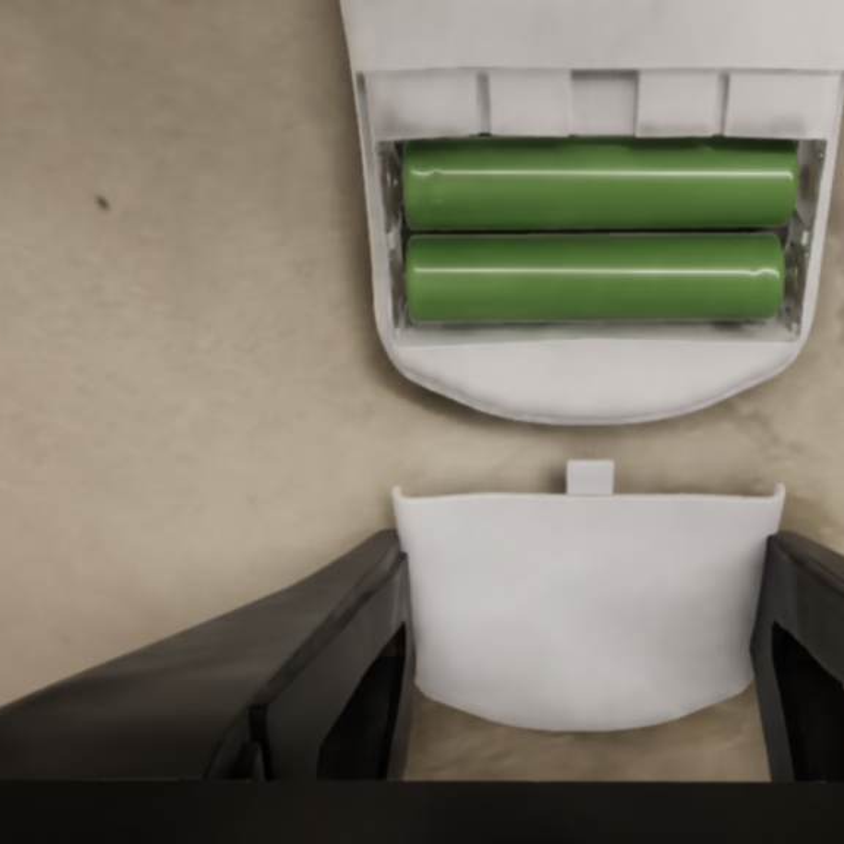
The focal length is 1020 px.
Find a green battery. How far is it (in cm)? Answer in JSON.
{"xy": [663, 279], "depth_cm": 11.6}
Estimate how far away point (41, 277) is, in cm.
13.2
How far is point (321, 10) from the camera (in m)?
0.12
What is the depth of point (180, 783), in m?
0.06
